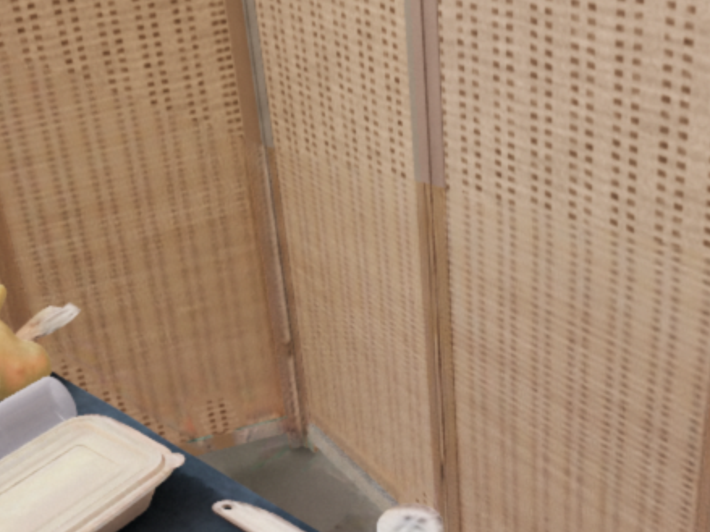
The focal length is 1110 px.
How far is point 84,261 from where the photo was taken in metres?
1.840

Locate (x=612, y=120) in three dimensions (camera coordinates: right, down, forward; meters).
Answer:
(0.255, -0.143, 1.140)

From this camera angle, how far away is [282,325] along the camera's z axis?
2.006m

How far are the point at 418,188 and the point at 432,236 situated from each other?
0.214ft

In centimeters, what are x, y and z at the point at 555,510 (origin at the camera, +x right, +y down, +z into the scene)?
(26.4, 32.3, 145.9)

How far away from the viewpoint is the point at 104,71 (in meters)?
1.715

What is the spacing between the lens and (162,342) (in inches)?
76.77

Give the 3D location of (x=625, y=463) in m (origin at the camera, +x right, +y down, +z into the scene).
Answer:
(0.317, 0.233, 1.309)

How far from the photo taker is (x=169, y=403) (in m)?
2.010

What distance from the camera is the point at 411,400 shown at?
66.17 inches

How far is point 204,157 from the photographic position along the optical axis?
182.4 cm

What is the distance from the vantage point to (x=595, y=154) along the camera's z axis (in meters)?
1.174

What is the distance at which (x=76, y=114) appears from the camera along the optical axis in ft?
5.675
